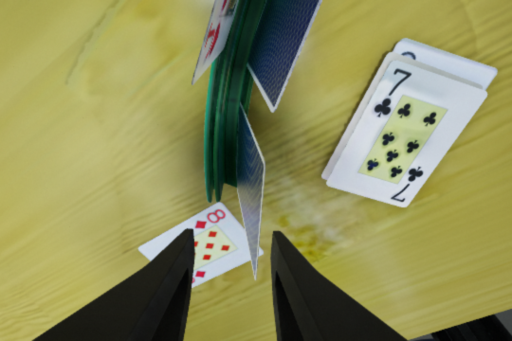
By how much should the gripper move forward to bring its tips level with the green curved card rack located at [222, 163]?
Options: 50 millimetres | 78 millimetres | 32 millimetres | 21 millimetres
78 millimetres
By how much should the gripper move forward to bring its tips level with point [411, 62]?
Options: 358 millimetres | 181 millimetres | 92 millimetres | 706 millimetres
92 millimetres
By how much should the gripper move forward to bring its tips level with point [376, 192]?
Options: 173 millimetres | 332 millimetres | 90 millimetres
90 millimetres
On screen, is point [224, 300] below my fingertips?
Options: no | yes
yes
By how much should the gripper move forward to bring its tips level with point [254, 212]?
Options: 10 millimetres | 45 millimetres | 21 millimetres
21 millimetres
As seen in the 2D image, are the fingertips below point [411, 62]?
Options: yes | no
yes
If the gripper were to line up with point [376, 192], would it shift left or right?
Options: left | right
right
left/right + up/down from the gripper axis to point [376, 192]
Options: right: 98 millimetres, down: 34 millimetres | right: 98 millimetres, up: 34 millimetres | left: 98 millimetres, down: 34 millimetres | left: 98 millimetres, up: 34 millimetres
right: 98 millimetres, down: 34 millimetres
